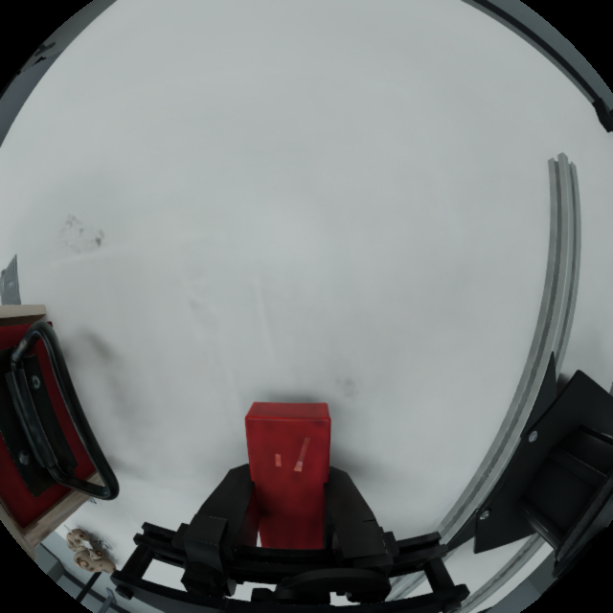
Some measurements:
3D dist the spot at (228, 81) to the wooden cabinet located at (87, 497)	29.1 centimeters.
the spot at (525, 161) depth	12.2 centimeters.
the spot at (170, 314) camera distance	12.2 centimeters.
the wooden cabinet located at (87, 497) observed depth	9.1 centimeters.
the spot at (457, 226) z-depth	12.3 centimeters.
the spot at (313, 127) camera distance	12.0 centimeters.
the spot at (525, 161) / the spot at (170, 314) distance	26.3 centimeters.
